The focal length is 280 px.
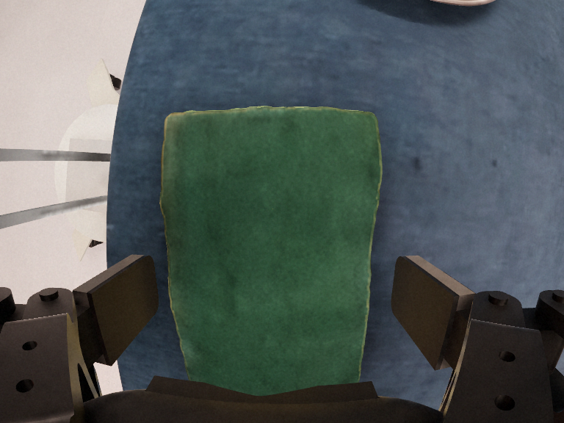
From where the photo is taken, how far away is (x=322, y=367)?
0.091 meters

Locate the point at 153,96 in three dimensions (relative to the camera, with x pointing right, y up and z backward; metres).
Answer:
(-0.055, 0.049, -0.106)

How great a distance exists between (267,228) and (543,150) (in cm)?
15.8

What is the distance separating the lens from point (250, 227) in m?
0.084

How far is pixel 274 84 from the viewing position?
10.6 cm

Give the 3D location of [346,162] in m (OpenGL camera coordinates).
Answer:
(0.019, 0.014, -0.081)

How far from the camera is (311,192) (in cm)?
8.2

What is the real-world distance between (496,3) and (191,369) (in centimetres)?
23.7

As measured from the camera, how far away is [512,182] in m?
0.110

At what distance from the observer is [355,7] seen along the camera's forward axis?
3.93 inches

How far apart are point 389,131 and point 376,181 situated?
3.9cm

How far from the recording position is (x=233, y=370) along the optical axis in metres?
0.091

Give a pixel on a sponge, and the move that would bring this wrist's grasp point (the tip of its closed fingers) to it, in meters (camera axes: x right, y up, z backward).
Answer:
[302,223], offset (0.009, 0.021, 0.016)

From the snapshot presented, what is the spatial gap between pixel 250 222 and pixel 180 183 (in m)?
0.024

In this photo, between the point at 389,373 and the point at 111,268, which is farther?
the point at 389,373

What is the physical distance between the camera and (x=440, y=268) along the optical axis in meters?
0.117

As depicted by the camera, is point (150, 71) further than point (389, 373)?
No
